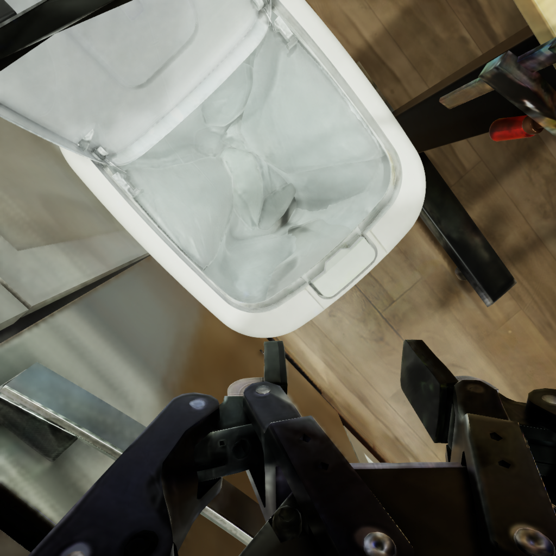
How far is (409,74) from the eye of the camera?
1.000m

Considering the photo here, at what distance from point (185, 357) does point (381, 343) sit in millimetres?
733

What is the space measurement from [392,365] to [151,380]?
868 mm

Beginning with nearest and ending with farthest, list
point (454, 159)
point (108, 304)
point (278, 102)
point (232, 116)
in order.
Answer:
point (108, 304) → point (278, 102) → point (232, 116) → point (454, 159)

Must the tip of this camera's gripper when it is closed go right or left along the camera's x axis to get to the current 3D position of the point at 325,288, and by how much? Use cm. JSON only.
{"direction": "right", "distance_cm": 3.1}

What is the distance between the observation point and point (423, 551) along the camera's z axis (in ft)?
0.230

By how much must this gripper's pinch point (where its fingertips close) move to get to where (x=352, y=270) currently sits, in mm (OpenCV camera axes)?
(63, -43, 318)

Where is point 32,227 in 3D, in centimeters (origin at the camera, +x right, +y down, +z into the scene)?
(-28.1, -5.8, 46.3)

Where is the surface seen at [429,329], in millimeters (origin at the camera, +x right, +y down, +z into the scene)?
(420, 143, 1127)

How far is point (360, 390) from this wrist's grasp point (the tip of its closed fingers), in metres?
1.038

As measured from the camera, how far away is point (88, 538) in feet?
0.230

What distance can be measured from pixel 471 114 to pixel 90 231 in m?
0.564

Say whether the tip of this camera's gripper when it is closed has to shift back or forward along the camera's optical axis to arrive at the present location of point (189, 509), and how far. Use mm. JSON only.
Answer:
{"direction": "back", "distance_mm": 67}

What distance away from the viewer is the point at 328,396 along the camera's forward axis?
3.742ft

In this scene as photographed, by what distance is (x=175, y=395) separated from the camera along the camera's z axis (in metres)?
0.426

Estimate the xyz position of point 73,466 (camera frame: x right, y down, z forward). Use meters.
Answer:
(-0.128, 0.118, 0.255)

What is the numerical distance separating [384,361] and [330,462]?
110.7cm

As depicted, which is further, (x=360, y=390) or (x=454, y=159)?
(x=360, y=390)

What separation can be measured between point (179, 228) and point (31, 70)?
0.221 m

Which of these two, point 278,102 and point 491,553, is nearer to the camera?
point 491,553

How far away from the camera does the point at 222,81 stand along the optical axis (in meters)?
0.486

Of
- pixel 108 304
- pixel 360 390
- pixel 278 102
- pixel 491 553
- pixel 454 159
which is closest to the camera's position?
pixel 491 553

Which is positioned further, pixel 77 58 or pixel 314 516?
pixel 77 58

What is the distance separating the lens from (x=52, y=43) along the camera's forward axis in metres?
0.314

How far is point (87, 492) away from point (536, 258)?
50.35 inches

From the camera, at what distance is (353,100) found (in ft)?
1.527

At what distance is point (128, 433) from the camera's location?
0.863 ft
